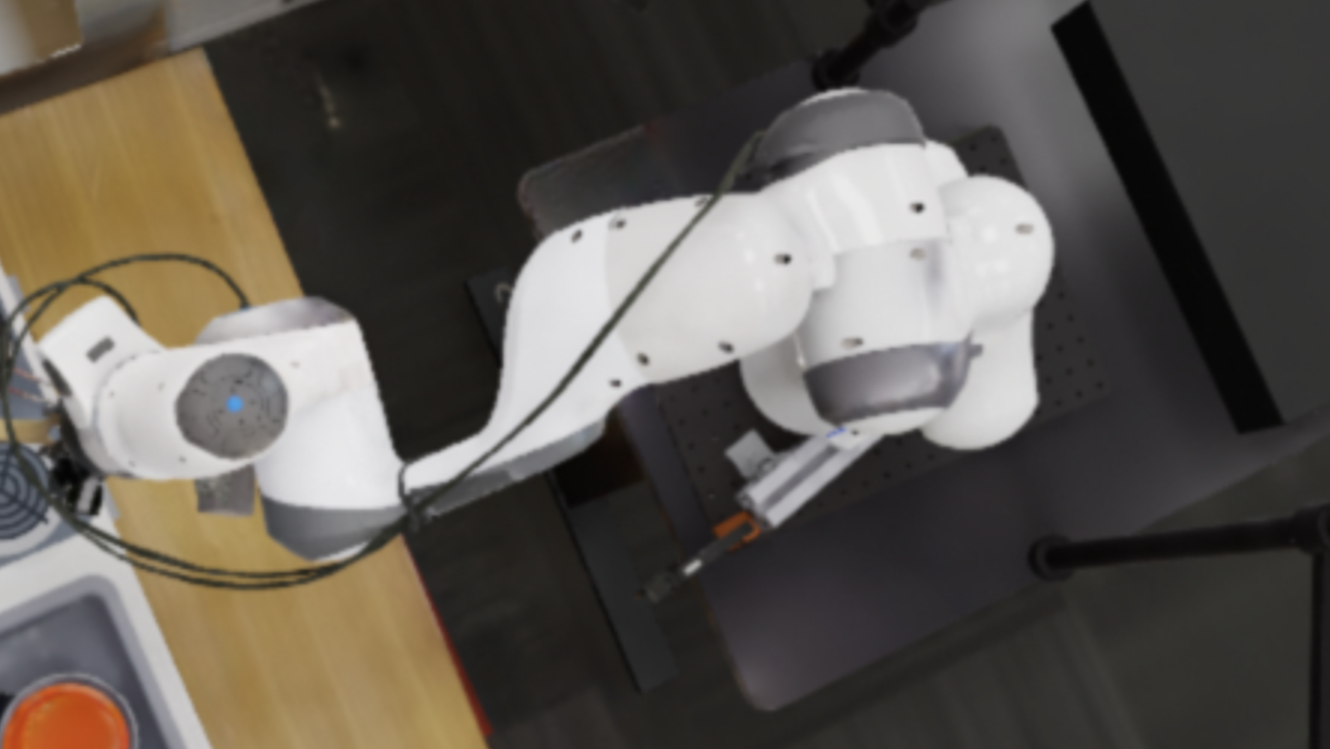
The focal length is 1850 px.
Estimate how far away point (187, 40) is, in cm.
258.3
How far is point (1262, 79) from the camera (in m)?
1.915
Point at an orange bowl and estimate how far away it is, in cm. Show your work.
Position in the image: (43, 738)
Endpoints: (2, 744), (128, 744)
Span in pixels = 128 - 2 = 126 px
True span ~ 11.0 cm
Depth = focal length * true span / span in pixels = 1850 * 11.0 / 126 = 161.5 cm
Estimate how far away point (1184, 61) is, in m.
1.902
